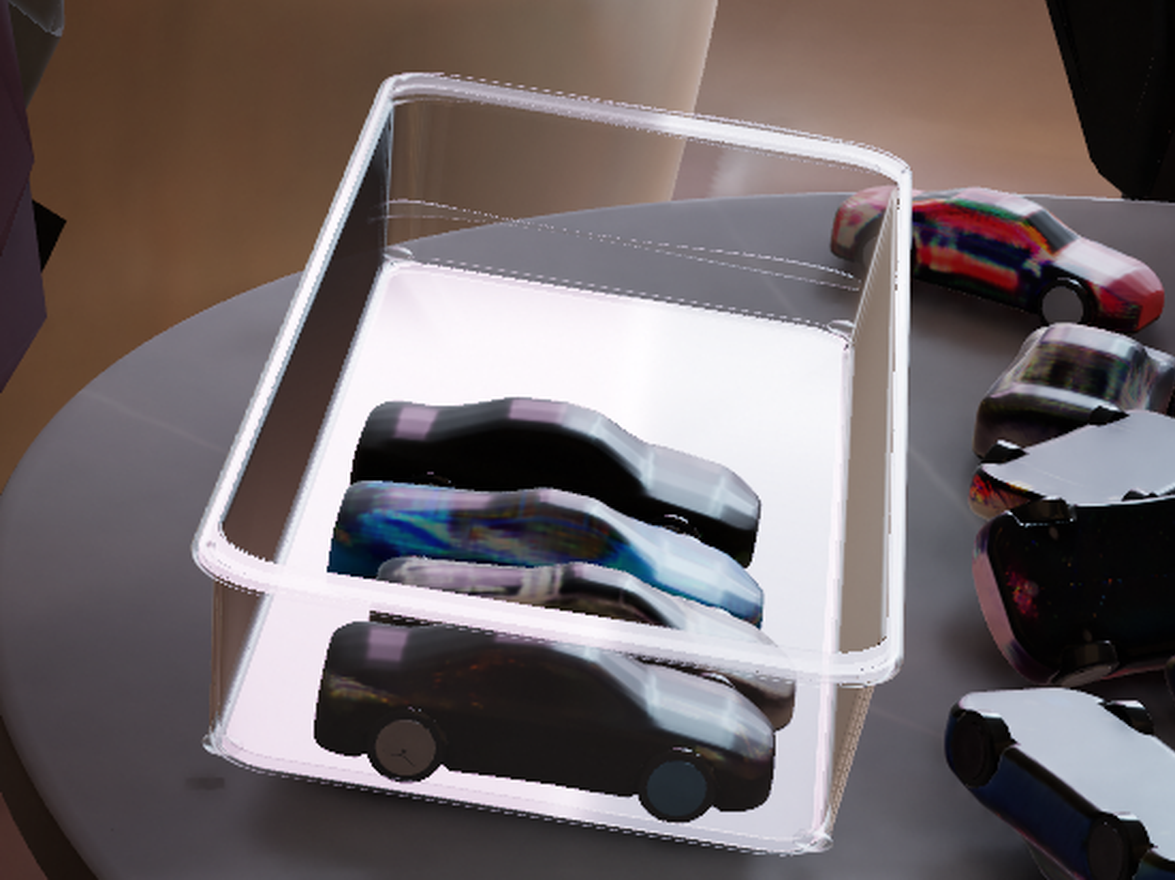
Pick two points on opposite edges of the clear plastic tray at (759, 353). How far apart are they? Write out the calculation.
Actual size ≈ 10.3 cm
Edge pixels: (247, 406), (905, 512)
Apparent size = √((905 − 247)² + (512 − 406)²) = 666 px
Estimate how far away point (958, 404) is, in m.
0.938
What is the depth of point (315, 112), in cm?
170.4
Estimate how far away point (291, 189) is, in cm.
170.5
